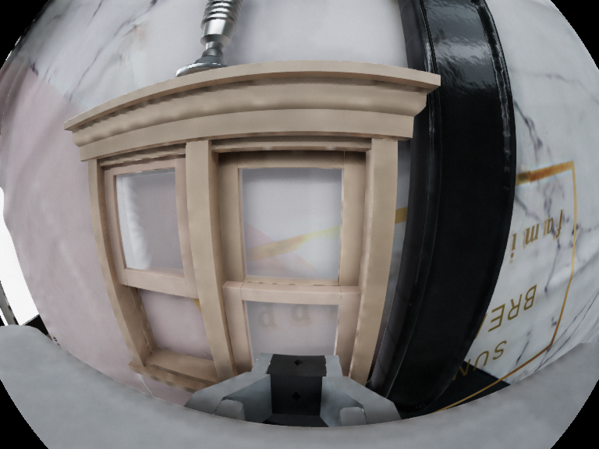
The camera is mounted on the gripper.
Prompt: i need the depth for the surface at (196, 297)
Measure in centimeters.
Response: It's 8.9 cm away.

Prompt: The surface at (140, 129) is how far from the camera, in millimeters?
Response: Depth: 69 mm.

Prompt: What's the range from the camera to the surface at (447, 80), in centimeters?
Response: About 6.3 cm from the camera.

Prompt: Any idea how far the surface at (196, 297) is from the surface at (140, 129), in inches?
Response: Approximately 2.9 in.

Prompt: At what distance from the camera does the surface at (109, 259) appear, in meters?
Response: The surface at (109, 259) sits about 0.087 m away.

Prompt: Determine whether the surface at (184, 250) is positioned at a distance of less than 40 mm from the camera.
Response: No

